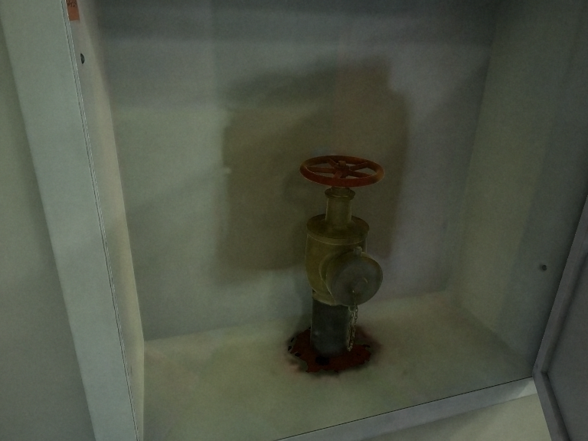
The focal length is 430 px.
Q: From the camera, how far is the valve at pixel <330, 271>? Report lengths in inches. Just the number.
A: 26.0
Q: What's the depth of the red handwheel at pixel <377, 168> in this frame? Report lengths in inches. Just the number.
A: 26.6
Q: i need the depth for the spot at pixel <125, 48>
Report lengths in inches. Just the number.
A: 24.4
